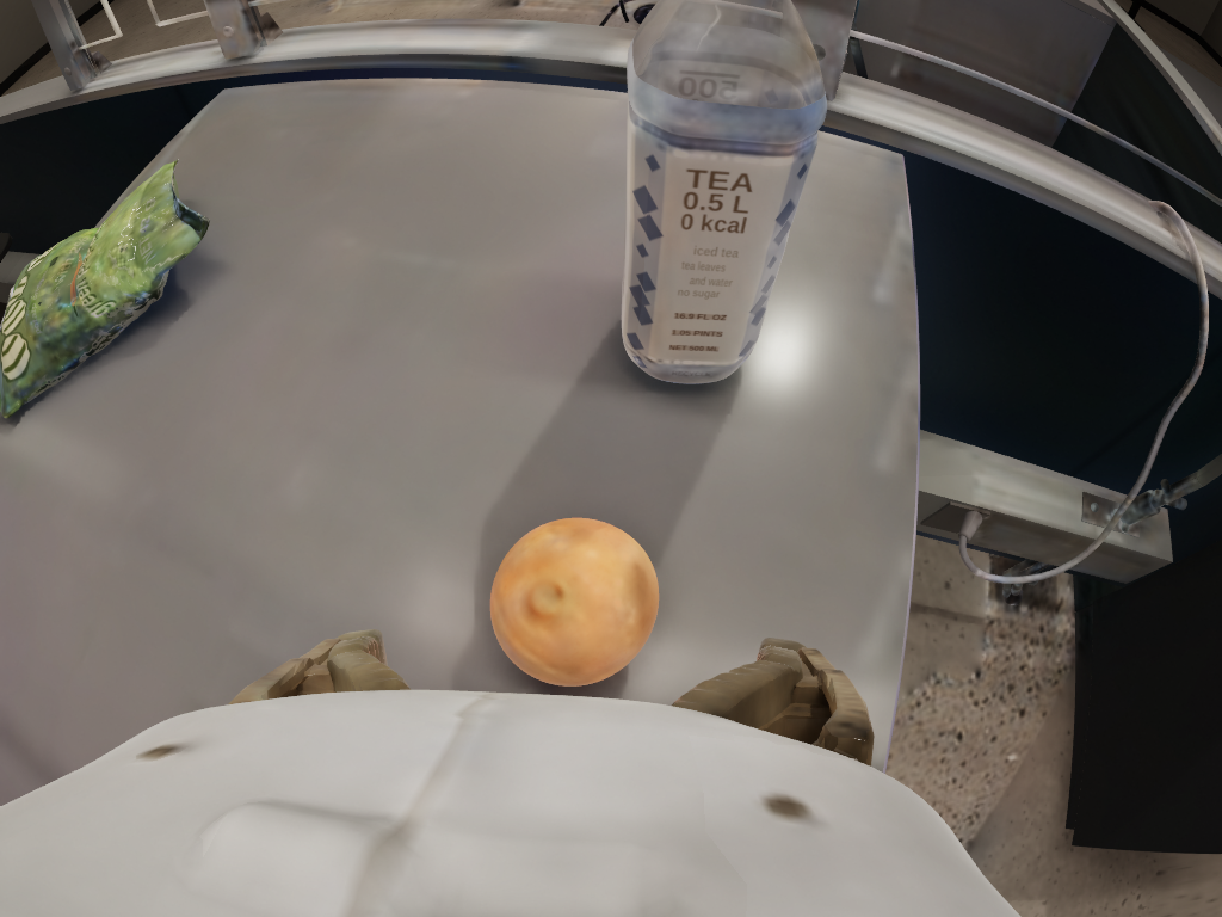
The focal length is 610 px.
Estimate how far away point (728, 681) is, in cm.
9.8
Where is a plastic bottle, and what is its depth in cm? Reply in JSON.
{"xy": [695, 242], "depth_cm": 19.4}
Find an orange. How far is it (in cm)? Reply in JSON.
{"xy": [587, 623], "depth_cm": 17.6}
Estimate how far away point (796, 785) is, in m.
0.04
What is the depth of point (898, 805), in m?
0.04
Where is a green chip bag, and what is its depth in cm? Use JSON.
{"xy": [67, 308], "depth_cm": 26.5}
